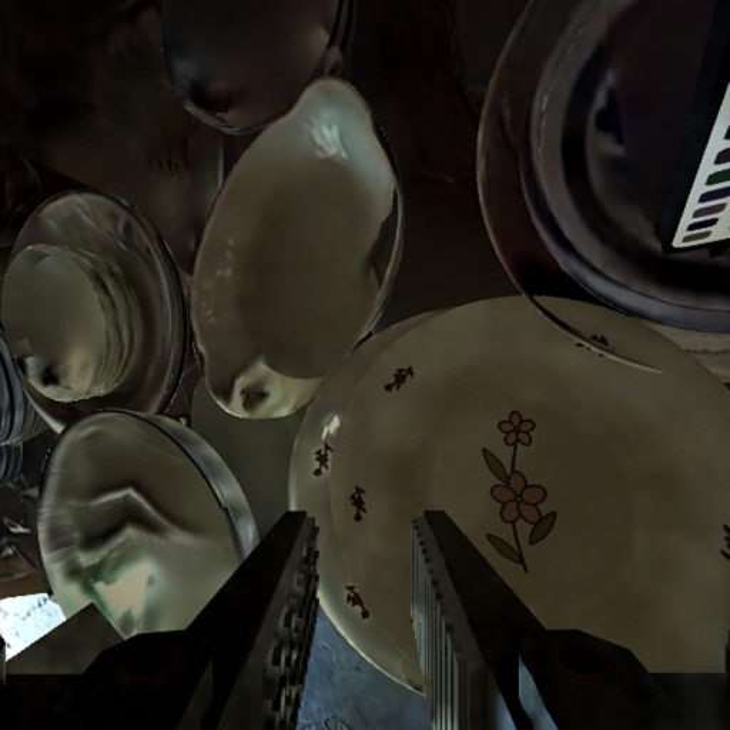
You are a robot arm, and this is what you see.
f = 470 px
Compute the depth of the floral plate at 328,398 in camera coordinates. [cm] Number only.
25.5

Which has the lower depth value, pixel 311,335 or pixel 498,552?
pixel 498,552

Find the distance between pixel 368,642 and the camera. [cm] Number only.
24.4

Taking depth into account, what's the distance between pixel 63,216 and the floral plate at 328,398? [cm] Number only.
26.4

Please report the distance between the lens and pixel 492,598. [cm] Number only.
6.4

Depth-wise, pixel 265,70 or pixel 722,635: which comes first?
pixel 722,635

